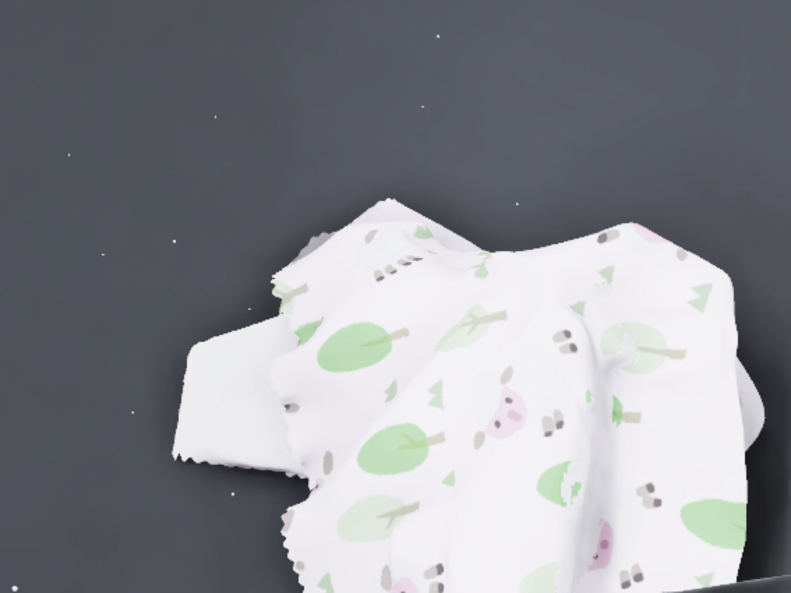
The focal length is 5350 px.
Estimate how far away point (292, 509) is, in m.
1.340
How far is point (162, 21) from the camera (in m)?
1.394
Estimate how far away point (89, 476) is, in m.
1.357
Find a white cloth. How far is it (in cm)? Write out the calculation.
Location: (479, 482)
Endpoints: (284, 546), (733, 290)
Apparent size = sqrt((733 - 284)^2 + (546 - 290)^2) = 517 px
Physical size: about 12.9 cm
Distance from the camera = focal length * physical size / apparent size = 5350 * 12.9 / 517 = 133.5 cm
